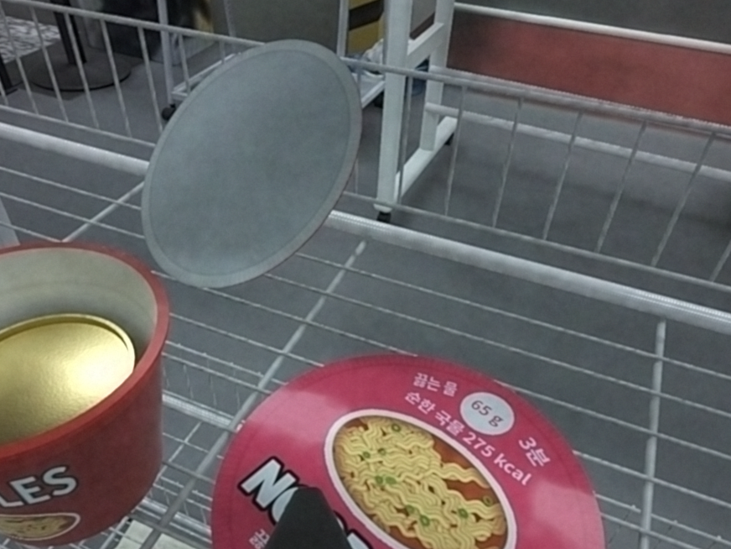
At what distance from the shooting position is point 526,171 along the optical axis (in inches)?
63.31

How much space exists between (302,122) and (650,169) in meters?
1.662

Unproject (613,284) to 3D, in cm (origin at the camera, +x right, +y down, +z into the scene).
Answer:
(12.8, 0.6, 31.4)

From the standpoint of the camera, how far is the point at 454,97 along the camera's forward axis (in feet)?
6.410

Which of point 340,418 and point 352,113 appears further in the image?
point 352,113

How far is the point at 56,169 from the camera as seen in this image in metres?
1.518

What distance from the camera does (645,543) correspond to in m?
0.215

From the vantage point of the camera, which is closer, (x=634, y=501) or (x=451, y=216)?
(x=634, y=501)

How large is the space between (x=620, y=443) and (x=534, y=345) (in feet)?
0.757

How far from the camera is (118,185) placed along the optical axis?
1.473 metres

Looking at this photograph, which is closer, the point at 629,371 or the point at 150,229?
the point at 150,229

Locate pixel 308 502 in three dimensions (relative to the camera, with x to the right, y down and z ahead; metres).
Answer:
(-0.010, 0.038, 0.097)

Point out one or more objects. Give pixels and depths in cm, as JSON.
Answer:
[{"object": "red container", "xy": [42, 493], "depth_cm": 17.2}]

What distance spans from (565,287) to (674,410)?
2.743 feet

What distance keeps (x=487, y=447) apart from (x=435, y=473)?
17 millimetres

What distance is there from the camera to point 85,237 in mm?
1305

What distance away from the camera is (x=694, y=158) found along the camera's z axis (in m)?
1.705

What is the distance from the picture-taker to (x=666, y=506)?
87.2 cm
